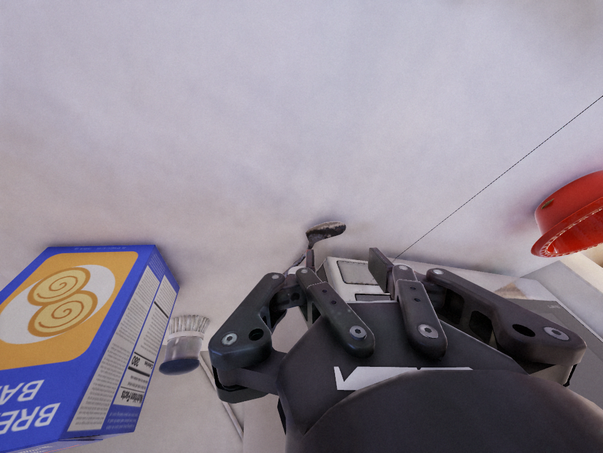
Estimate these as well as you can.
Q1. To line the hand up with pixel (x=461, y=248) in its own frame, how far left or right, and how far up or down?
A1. right: 225mm, down: 40mm

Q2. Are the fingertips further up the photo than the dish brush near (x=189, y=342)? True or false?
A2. true

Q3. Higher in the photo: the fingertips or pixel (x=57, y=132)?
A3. pixel (x=57, y=132)

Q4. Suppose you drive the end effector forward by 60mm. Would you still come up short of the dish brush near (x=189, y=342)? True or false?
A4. true

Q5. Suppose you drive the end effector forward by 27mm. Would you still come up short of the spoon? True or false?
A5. true

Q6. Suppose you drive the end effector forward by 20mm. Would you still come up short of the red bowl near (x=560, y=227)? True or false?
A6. true

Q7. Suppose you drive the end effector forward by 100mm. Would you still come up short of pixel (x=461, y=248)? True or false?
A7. true

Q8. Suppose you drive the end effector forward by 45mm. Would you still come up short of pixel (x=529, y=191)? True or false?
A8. true

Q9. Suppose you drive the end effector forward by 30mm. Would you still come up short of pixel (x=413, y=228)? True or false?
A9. true

